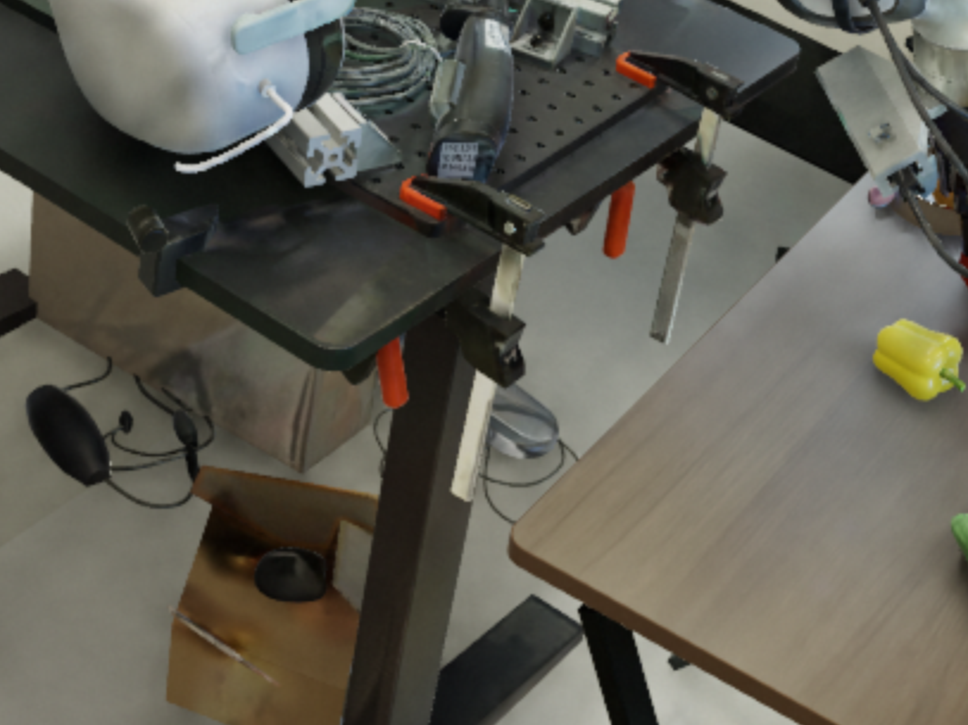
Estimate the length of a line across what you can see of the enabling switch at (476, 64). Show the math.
Real span ≈ 5.0 cm
Opposite edges: (444, 61), (513, 69)
Apparent span = √((513 − 444)² + (69 − 61)²) = 69 px
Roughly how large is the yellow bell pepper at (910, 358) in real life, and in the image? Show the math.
Real span ≈ 6.0 cm
Opposite edges: (877, 346), (958, 376)
Apparent span = √((958 − 877)² + (376 − 346)²) = 86 px
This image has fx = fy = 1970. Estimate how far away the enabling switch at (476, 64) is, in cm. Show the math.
Depth = focal length × real span / apparent span = 1970 × 5.0 / 69 = 142.8 cm
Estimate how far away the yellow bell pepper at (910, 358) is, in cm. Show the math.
Depth = focal length × real span / apparent span = 1970 × 6.0 / 86 = 137.4 cm
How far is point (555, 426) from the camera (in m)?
2.342
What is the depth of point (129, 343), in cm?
230.1
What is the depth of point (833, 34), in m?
3.336
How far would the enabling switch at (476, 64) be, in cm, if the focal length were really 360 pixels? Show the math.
Depth = focal length × real span / apparent span = 360 × 5.0 / 69 = 26.1 cm
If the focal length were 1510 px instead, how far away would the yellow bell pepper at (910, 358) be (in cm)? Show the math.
Depth = focal length × real span / apparent span = 1510 × 6.0 / 86 = 105.3 cm
